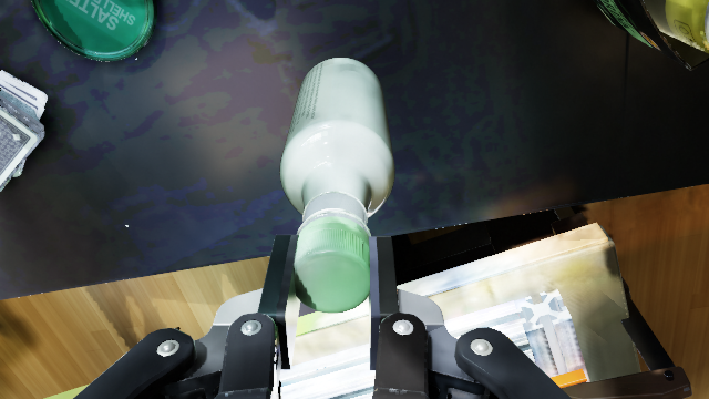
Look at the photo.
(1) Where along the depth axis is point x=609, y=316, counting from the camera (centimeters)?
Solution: Approximately 45.3 cm.
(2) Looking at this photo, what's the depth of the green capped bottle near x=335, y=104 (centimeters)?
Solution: Roughly 21.5 cm.
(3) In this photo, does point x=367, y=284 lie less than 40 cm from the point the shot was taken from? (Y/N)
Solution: Y
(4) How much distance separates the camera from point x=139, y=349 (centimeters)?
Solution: Estimated at 11.9 cm.
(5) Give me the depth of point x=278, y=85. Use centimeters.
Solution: I'd estimate 39.8 cm.
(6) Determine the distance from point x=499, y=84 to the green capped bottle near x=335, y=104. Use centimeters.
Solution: They're about 22.2 cm apart.
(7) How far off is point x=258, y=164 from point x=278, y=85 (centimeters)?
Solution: Roughly 7.3 cm in a straight line.
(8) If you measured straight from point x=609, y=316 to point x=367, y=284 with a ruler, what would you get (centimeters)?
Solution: Looks like 38.2 cm.
